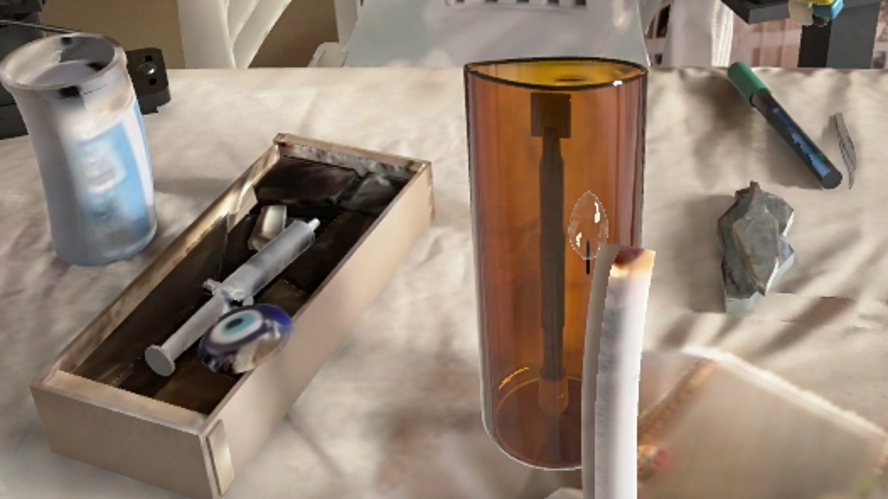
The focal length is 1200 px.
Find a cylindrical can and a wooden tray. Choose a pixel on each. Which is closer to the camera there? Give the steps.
Cylindrical can: pixel (88, 127), depth ≈ 60.7 cm
Wooden tray: pixel (137, 429), depth ≈ 50.0 cm
Compare the depths: 50.0 < 60.7
Closer to the camera: wooden tray
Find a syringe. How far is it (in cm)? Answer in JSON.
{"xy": [290, 245], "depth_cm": 59.3}
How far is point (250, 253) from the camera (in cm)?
60.9
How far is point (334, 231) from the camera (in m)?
0.615
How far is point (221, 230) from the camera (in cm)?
61.9
